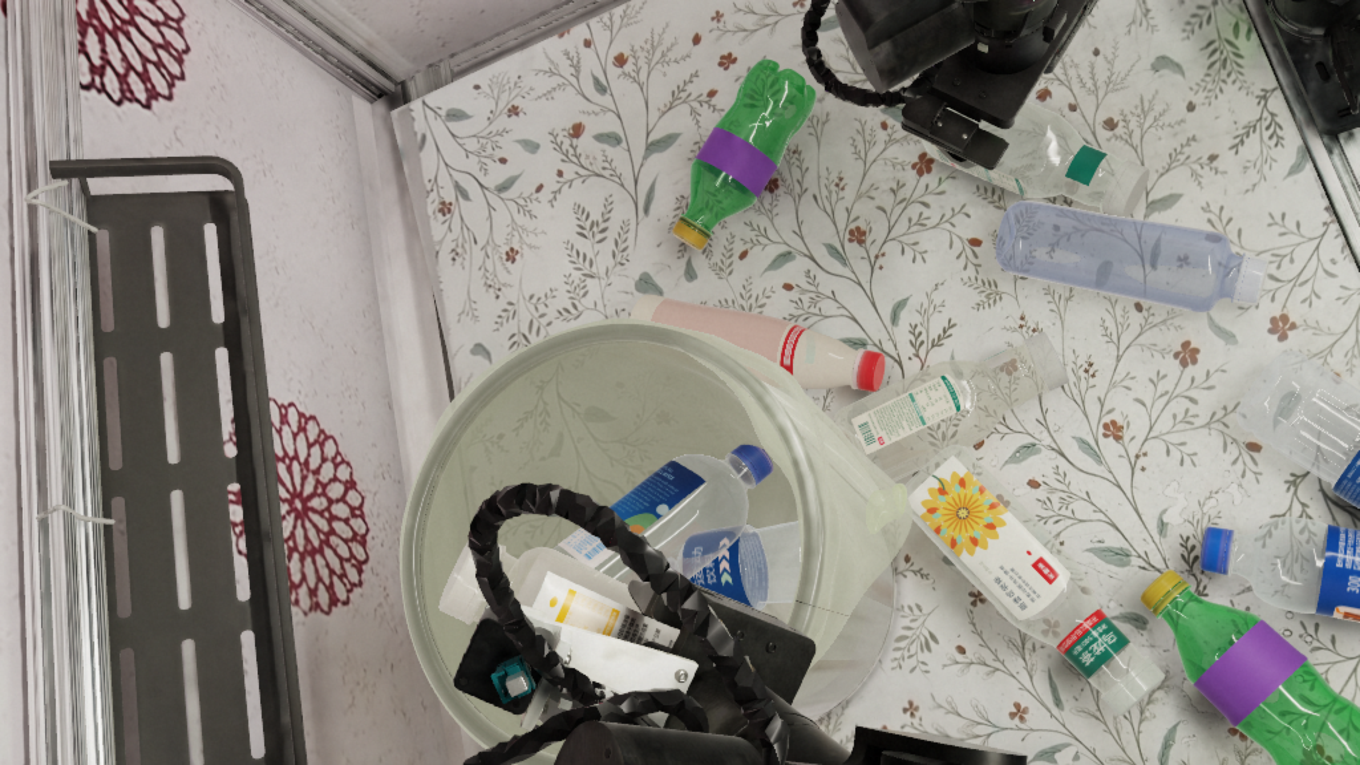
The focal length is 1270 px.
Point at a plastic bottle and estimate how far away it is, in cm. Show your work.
Location: (1032, 591)
Edges: (924, 466), (1123, 677)
Apparent size = sqrt((1123 - 924)**2 + (677 - 466)**2) = 290 px
Actual size ~ 18.7 cm
Depth = focal length * actual size / apparent size = 1270 * 18.7 / 290 = 81.9 cm
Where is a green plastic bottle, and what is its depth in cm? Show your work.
Location: (1250, 671)
Edges: (1228, 720), (1296, 649)
Apparent size = sqrt((1296 - 1228)**2 + (720 - 649)**2) = 98 px
Actual size ~ 6.1 cm
Depth = focal length * actual size / apparent size = 1270 * 6.1 / 98 = 79.1 cm
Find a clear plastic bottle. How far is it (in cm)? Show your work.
Location: (1288, 558)
Edges: (1291, 610), (1306, 519)
Apparent size = sqrt((1306 - 1291)**2 + (610 - 519)**2) = 92 px
Actual size ~ 5.8 cm
Depth = focal length * actual size / apparent size = 1270 * 5.8 / 92 = 80.1 cm
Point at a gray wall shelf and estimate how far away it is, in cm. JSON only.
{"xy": [165, 741], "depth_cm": 69.9}
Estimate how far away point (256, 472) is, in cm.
77.0
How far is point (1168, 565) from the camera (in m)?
0.867
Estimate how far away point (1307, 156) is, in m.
0.895
